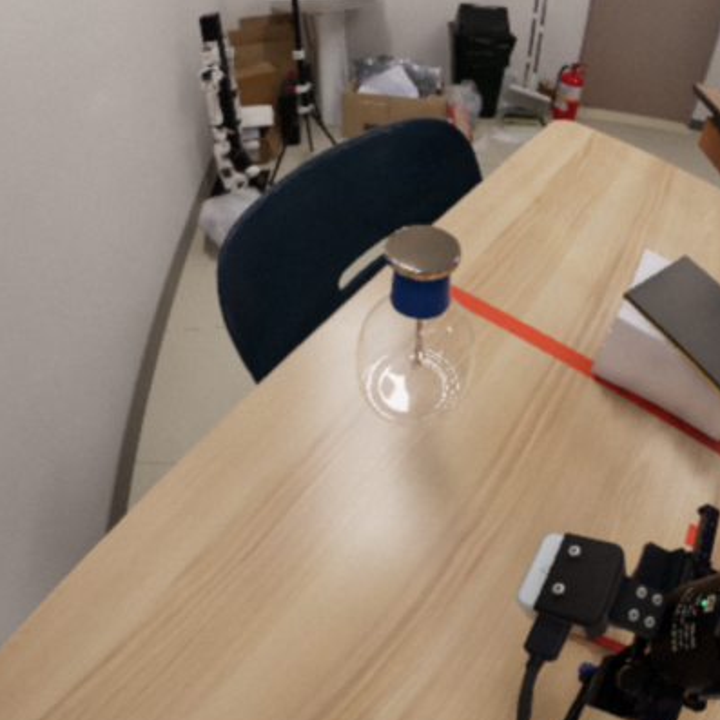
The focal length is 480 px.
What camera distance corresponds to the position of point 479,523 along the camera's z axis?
33.7 cm

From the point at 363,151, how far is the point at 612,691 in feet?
1.891

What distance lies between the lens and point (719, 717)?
0.704 ft

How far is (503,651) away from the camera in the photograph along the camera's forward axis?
277 mm

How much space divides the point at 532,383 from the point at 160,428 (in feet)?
3.609

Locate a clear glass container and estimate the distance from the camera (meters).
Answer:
[392,365], 0.327 meters

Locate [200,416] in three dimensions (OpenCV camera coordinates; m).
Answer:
(-0.440, 0.156, 1.255)

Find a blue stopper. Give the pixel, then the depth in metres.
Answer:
(427, 294), 0.293 metres

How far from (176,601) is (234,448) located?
134 millimetres

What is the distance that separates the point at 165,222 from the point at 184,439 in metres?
0.735

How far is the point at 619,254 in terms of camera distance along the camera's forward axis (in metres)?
0.512

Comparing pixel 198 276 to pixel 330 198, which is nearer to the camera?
pixel 330 198

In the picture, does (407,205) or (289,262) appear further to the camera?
(407,205)

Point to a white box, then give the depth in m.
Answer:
[675, 383], 0.353 m

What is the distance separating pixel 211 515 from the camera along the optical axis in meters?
0.347

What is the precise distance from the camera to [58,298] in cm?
86.1

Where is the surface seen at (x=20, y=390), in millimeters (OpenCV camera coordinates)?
(-629, 63, 726)

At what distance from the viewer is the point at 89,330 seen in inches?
39.04

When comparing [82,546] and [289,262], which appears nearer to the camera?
[289,262]

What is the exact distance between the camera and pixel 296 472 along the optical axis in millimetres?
368
